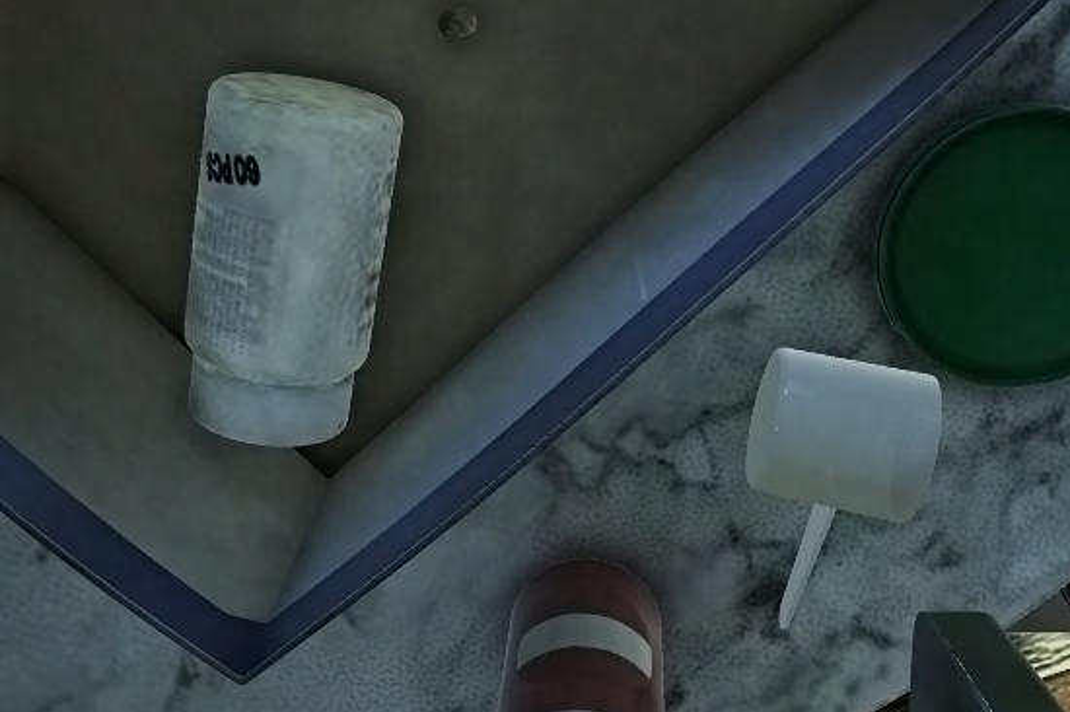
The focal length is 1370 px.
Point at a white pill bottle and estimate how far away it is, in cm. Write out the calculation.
Pixel: (273, 308)
Endpoints: (257, 445), (310, 77)
Span in pixels = sqrt((310 - 257)**2 + (445 - 77)**2) = 372 px
Real span ~ 10.2 cm
Depth = focal length * real span / span in pixels = 1370 * 10.2 / 372 = 37.6 cm
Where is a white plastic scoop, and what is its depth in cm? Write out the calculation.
Pixel: (864, 467)
Endpoints: (747, 480), (915, 512)
Span in pixels = sqrt((915 - 747)**2 + (512 - 480)**2) = 171 px
Real span ~ 5.0 cm
Depth = focal length * real span / span in pixels = 1370 * 5.0 / 171 = 40.1 cm
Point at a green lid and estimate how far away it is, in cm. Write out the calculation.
Pixel: (1030, 248)
Endpoints: (1022, 103), (1022, 386)
Span in pixels = 386 - 103 = 283 px
Real span ~ 8.8 cm
Depth = focal length * real span / span in pixels = 1370 * 8.8 / 283 = 42.6 cm
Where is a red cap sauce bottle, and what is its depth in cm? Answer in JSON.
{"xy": [563, 693], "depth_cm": 37.7}
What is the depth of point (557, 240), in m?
0.413
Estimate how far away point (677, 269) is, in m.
0.328
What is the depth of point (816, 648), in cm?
46.5
